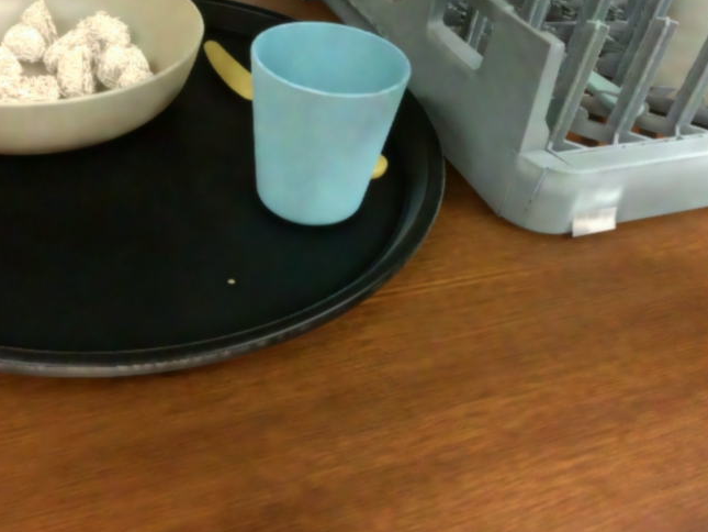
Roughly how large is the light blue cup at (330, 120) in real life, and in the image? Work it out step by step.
Real span ~ 10.4 cm
Edge pixels: (330, 23), (330, 223)
Span in pixels = 223 - 23 = 200 px
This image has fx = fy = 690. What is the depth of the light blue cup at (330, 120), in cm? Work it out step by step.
Depth = focal length * real span / span in pixels = 690 * 10.4 / 200 = 35.9 cm
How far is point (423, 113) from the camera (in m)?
0.43
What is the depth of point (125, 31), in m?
0.47
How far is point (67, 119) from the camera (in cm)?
34.5
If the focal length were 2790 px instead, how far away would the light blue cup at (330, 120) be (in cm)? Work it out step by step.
Depth = focal length * real span / span in pixels = 2790 * 10.4 / 200 = 145.1 cm
